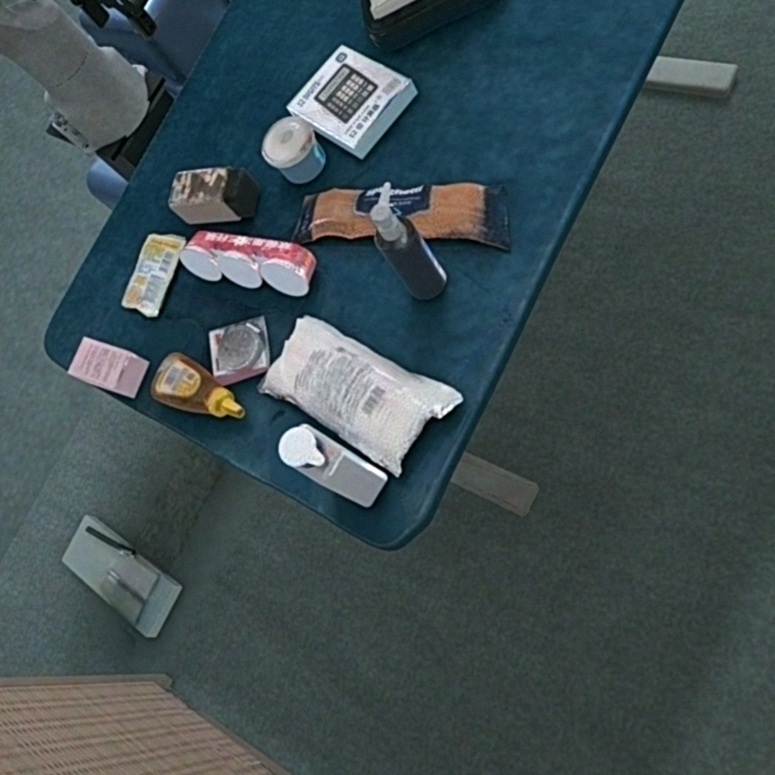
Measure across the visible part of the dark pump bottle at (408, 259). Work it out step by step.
Real size ~ 4.5 cm
Edge pixels: (394, 270), (427, 247)
Size in pixels = sqrt((427 - 394)**2 + (270 - 247)**2) = 40 px
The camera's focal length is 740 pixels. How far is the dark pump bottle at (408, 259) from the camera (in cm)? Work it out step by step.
Depth = focal length * real size / size in pixels = 740 * 4.5 / 40 = 83.2 cm
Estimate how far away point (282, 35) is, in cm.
119.5
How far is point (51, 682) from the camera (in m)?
1.393
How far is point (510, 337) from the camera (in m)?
0.856
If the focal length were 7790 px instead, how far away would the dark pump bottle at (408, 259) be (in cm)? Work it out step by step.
Depth = focal length * real size / size in pixels = 7790 * 4.5 / 40 = 876.4 cm
